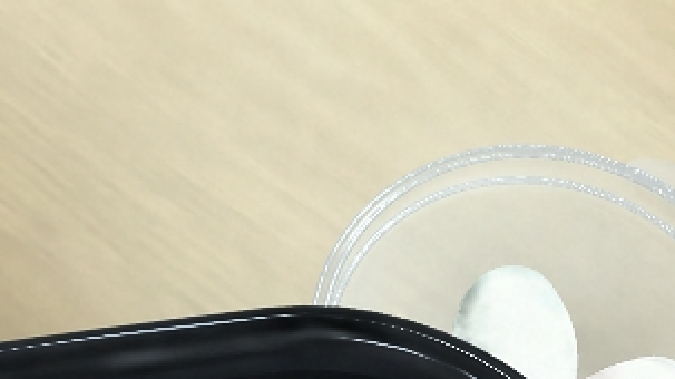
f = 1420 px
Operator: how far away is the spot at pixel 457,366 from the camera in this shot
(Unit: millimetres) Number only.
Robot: 148
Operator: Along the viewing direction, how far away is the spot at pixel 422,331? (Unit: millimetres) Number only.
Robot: 149
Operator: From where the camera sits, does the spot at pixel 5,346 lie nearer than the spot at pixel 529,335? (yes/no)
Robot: yes
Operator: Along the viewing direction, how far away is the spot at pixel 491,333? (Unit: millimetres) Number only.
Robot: 289
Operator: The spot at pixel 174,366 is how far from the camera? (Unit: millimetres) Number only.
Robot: 147
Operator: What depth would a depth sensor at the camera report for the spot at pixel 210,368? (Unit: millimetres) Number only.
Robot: 149
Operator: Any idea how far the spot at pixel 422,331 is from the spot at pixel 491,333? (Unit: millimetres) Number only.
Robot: 142
